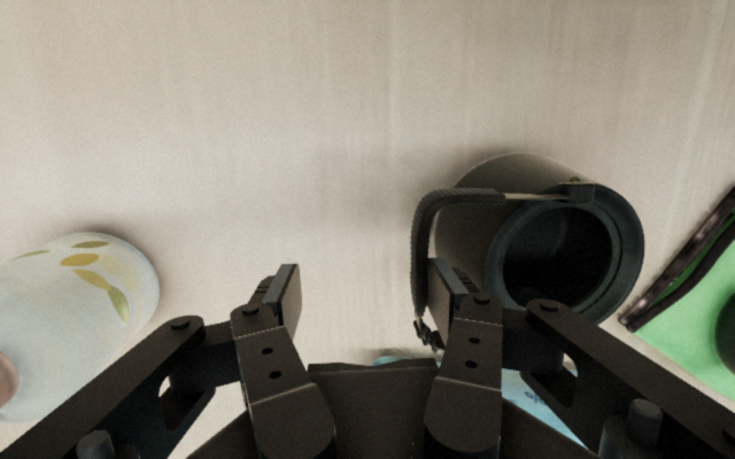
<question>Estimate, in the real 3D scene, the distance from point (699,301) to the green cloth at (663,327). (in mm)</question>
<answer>Around 29 mm</answer>
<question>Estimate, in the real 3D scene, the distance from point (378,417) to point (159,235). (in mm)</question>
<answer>Around 185 mm</answer>
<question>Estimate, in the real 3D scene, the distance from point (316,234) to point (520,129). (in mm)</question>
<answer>Around 135 mm</answer>
